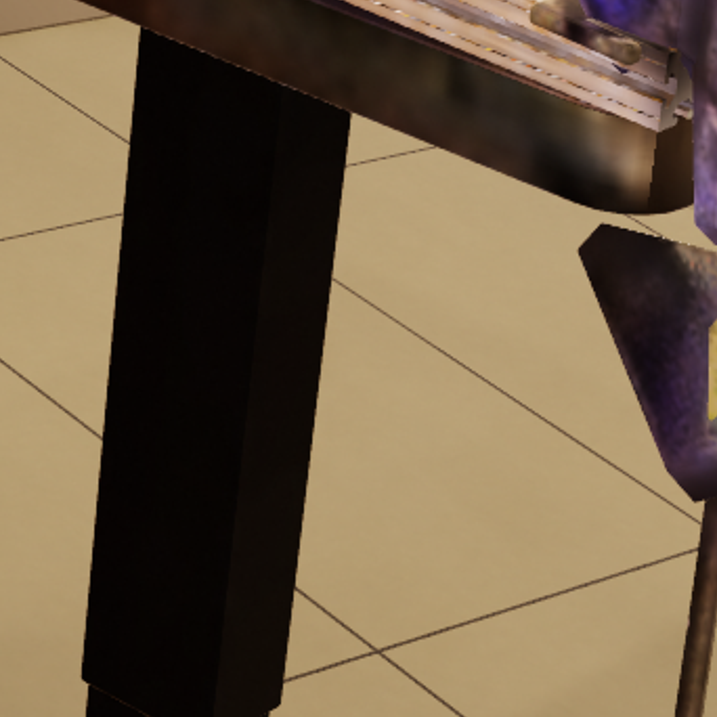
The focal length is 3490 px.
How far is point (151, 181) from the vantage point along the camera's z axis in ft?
4.462

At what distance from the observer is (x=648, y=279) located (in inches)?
42.20

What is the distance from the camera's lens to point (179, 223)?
135.7 centimetres

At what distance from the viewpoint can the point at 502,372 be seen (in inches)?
102.64

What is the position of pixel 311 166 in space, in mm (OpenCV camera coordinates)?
(-18, -74, 1341)

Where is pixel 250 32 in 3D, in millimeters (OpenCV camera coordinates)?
(-35, -106, 1129)

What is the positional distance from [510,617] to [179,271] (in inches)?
37.99

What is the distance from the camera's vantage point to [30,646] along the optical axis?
7.213 ft

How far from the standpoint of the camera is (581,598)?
7.624ft

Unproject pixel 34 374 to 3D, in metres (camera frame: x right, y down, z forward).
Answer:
(-0.234, 0.011, 2.524)

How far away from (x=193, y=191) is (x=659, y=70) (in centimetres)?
36.0

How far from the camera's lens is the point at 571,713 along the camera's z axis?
2196 millimetres

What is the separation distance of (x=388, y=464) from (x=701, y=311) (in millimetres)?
1404

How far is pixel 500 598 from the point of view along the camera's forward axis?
2.312 meters

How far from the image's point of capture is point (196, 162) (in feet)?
4.405
